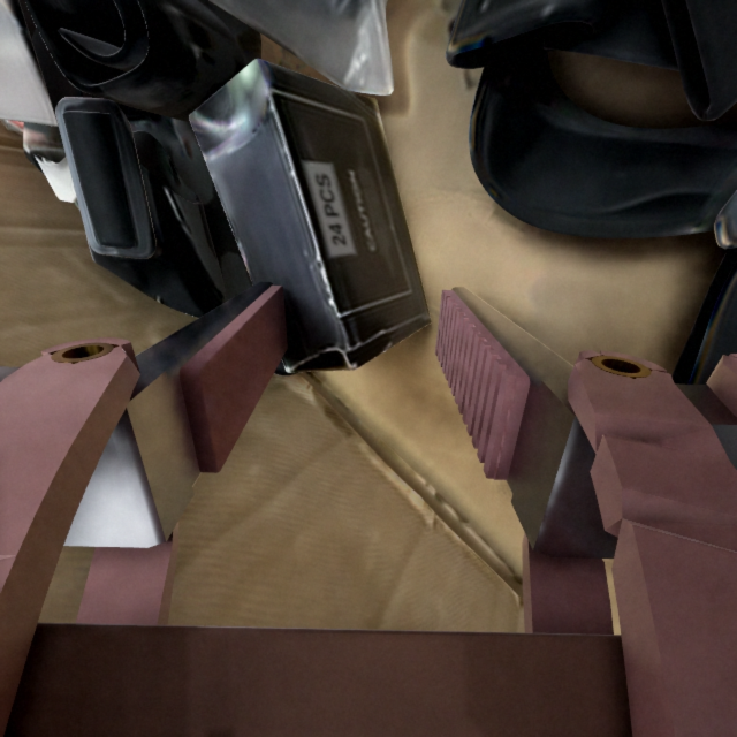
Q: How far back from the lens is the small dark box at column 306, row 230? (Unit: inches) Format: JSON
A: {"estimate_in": 3.6}
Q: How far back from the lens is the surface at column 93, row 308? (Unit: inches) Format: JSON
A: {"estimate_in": 5.1}
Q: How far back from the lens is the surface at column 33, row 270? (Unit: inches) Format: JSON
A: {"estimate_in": 5.1}
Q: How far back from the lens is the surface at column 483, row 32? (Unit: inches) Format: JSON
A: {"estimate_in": 2.5}
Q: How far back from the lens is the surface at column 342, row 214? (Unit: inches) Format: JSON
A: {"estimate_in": 3.9}
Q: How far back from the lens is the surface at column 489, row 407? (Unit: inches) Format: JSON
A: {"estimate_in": 2.4}
